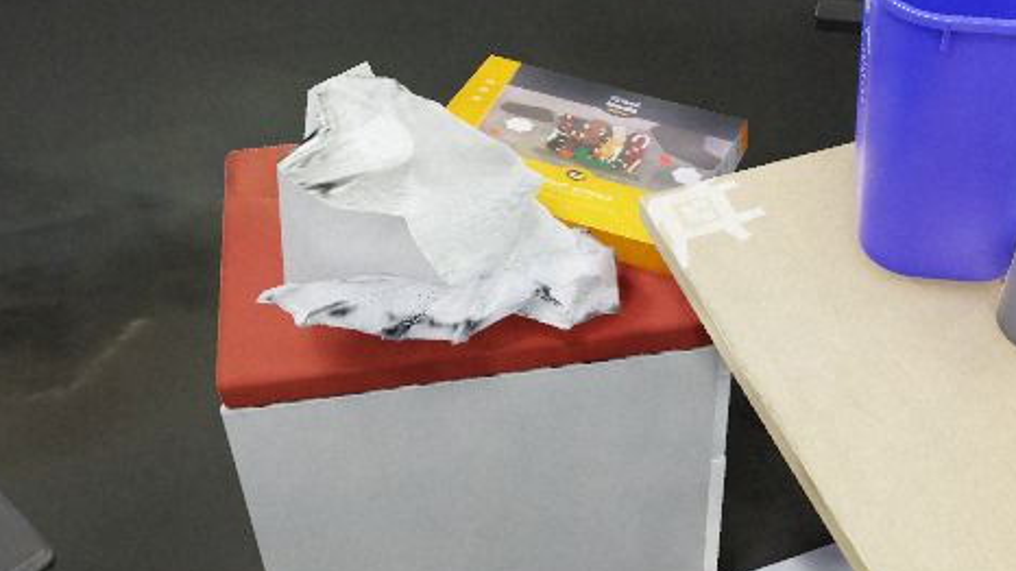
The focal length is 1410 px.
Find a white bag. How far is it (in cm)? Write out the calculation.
Location: (384, 258)
Edges: (432, 339), (466, 124)
Size in the image = sqrt((466 - 432)^2 + (339 - 124)^2) = 218 px
Physical size: about 21.9 cm
Distance from the camera = focal length * physical size / size in the image = 1410 * 21.9 / 218 = 141.6 cm
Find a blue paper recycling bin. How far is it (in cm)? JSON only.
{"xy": [966, 11], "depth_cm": 140.5}
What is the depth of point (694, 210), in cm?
138.8
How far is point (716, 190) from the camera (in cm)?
141.1
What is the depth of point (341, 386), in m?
1.489
